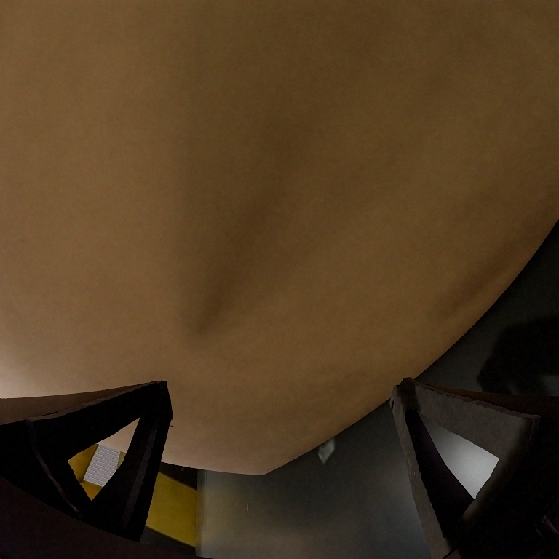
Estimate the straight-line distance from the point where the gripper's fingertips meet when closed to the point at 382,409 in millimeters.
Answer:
87

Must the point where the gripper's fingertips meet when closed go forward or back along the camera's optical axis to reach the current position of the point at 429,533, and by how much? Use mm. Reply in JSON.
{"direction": "back", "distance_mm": 46}

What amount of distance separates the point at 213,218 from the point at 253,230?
0.036 feet

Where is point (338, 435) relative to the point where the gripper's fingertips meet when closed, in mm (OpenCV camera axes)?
(42, 70, 82)

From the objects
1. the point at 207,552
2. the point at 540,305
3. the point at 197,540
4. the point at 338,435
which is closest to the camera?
the point at 540,305

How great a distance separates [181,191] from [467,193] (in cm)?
8.0

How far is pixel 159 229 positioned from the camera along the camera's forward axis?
69 mm

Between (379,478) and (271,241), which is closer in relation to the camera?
(271,241)

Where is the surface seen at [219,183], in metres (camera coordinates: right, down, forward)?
(-0.014, -0.023, 0.062)

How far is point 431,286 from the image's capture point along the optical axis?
0.286 ft

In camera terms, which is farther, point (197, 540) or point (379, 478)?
point (197, 540)

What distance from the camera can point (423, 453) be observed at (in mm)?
69

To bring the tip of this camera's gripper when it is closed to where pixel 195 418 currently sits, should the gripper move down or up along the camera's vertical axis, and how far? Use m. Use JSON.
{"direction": "down", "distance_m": 0.041}

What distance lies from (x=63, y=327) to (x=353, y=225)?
0.122 metres

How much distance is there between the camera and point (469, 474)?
7.6 cm

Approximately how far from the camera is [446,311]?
9.7 centimetres

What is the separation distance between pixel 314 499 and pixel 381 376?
0.138m

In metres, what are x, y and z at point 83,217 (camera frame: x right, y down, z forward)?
(-0.057, -0.018, 0.064)

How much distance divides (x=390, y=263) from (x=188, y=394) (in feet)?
0.373

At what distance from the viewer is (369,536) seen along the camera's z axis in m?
0.106

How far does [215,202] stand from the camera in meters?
0.066

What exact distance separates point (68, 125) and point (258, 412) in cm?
15.4

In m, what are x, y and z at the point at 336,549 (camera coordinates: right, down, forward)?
(0.039, 0.186, 0.121)

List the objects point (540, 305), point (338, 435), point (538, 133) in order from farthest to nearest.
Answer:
point (338, 435) → point (540, 305) → point (538, 133)

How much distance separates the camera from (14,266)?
72 millimetres

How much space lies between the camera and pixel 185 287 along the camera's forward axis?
0.083 m

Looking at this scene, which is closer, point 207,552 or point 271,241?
point 271,241
